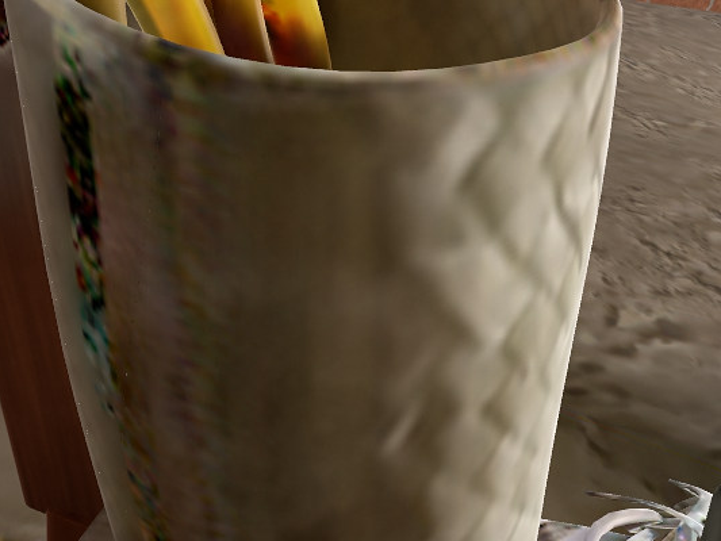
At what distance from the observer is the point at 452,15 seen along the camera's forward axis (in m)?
0.129

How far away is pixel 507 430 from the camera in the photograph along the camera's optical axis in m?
0.091

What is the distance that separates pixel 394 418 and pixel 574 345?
104.0 centimetres

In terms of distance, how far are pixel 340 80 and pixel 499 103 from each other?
17 mm

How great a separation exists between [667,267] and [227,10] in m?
1.307

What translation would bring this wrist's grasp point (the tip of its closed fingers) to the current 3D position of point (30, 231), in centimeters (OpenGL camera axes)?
(-6.4, 3.9, -7.5)

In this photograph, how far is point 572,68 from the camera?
74mm

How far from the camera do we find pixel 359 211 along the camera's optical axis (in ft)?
0.218

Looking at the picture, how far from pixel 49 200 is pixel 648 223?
4.736 feet

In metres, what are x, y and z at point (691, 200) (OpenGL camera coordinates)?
(0.609, 0.128, -1.539)

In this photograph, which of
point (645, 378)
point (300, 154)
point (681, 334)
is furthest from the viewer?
point (681, 334)

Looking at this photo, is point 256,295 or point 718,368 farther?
point 718,368

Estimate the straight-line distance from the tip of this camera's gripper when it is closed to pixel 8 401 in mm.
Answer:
133

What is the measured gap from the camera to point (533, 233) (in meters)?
0.079

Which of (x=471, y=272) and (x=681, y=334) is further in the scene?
(x=681, y=334)

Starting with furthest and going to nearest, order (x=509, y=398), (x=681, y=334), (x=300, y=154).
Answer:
(x=681, y=334), (x=509, y=398), (x=300, y=154)

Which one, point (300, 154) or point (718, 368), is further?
point (718, 368)

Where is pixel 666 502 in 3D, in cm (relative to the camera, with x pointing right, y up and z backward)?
(32.3, -24.5, -88.6)

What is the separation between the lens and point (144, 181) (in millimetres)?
65

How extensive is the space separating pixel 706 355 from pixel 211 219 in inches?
46.18

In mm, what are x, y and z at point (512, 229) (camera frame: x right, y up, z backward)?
(14, 4, -76)

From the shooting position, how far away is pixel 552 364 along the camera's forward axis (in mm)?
95

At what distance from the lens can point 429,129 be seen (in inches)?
2.57

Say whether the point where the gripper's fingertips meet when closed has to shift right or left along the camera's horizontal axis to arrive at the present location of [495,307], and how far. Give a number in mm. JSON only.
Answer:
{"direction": "right", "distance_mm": 17}

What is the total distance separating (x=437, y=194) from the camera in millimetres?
69

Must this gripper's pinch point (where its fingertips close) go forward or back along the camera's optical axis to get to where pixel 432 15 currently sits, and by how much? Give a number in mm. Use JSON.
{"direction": "forward", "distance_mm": 34}
